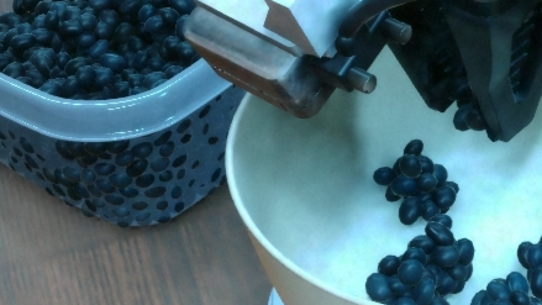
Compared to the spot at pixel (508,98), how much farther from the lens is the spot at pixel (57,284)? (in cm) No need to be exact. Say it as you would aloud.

thirteen centimetres

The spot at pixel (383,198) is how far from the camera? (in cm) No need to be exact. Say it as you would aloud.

sixty-five centimetres

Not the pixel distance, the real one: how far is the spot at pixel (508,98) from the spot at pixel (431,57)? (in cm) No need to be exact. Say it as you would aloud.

three centimetres

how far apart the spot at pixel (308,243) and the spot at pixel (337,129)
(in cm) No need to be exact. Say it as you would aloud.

five centimetres

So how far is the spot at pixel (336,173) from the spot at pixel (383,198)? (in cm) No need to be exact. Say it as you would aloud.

two centimetres

